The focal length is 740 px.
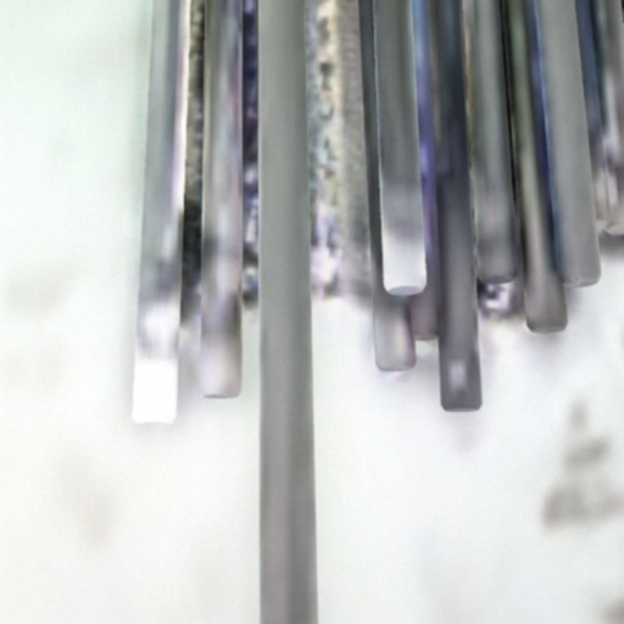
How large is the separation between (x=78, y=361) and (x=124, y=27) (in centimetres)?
6.4

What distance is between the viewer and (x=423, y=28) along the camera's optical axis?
0.138 metres

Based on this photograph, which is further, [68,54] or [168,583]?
[68,54]

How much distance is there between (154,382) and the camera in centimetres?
11.8

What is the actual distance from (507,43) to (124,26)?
0.238 ft

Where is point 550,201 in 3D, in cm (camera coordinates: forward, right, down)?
(12.9, 4.2, -1.9)

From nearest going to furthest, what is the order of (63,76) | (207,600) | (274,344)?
(274,344) → (207,600) → (63,76)

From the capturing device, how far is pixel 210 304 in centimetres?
12.3

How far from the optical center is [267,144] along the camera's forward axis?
10.1cm

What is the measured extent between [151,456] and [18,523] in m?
0.023

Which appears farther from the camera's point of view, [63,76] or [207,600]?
[63,76]

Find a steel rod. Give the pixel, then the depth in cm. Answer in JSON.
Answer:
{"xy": [280, 207], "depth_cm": 9.8}

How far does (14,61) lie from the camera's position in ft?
0.450

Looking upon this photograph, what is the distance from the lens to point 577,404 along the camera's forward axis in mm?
129

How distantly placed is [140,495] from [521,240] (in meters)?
0.078

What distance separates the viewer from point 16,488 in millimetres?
119

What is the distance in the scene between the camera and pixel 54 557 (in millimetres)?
117

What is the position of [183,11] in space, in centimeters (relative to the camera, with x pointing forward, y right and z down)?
(13.5, -2.3, -5.5)
